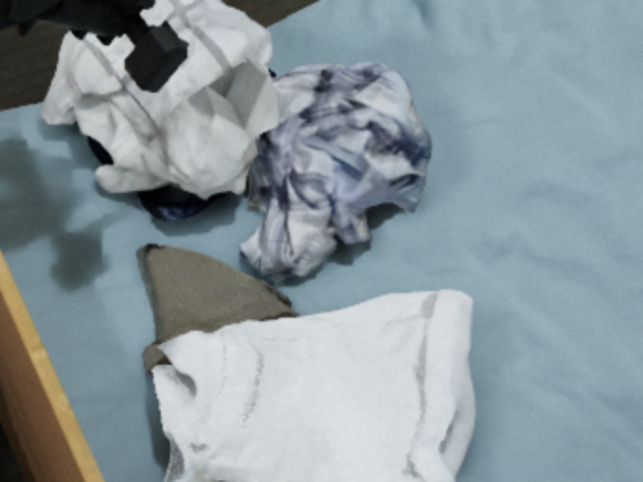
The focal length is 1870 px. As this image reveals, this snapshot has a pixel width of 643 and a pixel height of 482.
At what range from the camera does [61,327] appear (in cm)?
218.3

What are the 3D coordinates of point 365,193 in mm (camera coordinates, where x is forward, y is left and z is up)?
(2197, -52, 55)

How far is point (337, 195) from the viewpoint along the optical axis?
219.0 cm

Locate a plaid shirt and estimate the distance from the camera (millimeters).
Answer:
[328, 118], 2232 millimeters

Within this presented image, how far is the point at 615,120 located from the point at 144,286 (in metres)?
0.636

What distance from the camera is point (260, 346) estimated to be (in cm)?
213.2

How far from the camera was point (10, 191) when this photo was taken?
2273mm

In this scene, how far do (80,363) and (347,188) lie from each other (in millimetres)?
367

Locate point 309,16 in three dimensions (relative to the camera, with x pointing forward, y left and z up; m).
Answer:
(2.451, 0.016, 0.294)

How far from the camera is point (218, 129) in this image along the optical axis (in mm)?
2150

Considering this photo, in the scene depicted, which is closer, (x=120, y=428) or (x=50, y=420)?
(x=50, y=420)

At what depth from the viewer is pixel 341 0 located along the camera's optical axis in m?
2.448

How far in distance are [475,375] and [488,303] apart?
10.1 centimetres

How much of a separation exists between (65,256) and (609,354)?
2.140 ft

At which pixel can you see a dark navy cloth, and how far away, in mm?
[161,206], 2252 mm

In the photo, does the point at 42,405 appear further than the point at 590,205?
No

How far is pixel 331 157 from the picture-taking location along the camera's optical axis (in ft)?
7.237

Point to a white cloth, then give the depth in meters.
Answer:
[275, 428], 2.057 meters

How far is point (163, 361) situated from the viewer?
7.020ft
